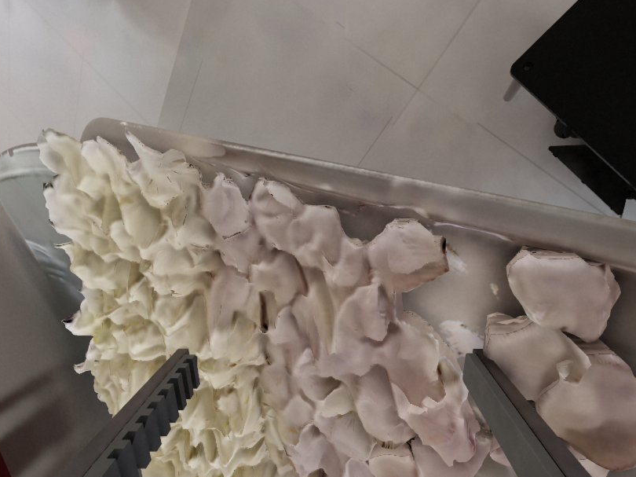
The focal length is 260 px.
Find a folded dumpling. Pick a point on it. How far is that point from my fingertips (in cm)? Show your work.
Where the fingertips would meet: pixel (330, 365), depth ≈ 9.0 cm
Folded dumpling: pixel (557, 300), depth ≈ 7.3 cm
Ahead = object depth - fingertip depth = 7.3 - 9.0 = -1.7 cm
Right of the fingertips ≈ 6.4 cm
Down from the fingertips ≈ -2.7 cm
Total distance = √(ahead² + right² + down²) = √((-1.7)² + 6.4² + (-2.7)²) = 7.2 cm
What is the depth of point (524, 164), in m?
0.689
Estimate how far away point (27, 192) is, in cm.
25.5
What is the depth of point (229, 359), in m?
0.134
